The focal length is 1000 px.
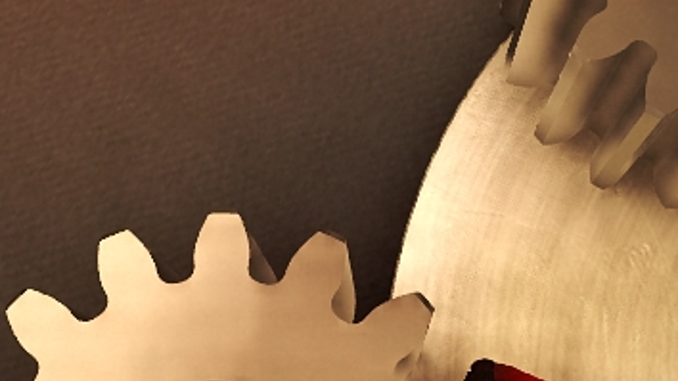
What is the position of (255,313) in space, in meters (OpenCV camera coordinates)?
(-0.006, 0.009, 0.075)

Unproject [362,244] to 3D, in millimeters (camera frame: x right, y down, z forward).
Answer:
(3, 7, 122)

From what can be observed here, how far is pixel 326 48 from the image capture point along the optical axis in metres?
0.129

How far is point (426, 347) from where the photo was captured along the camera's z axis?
0.362 ft

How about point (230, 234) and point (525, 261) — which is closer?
point (230, 234)

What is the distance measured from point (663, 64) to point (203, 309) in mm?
48

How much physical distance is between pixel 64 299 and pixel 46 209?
0.012 m

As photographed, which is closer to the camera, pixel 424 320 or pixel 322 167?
pixel 424 320

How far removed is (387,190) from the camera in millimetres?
124

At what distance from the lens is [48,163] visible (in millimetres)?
127

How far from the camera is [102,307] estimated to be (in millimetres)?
121

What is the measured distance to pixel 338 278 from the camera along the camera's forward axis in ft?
0.249

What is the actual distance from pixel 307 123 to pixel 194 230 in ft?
0.064

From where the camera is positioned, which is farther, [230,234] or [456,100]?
[456,100]

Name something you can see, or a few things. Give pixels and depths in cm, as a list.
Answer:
- silver planetary gear [295,343]: 7.5 cm

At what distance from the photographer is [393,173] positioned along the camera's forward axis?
4.90 inches

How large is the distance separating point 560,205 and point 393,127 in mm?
24

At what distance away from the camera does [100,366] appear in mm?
75
